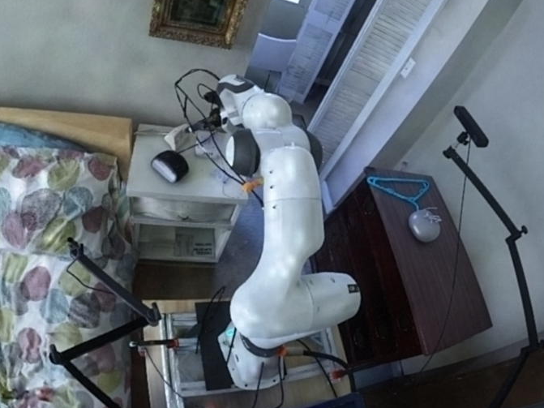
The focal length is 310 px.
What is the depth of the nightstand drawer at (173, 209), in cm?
128.1
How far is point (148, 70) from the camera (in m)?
1.09
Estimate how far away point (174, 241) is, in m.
1.55
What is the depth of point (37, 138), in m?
0.98
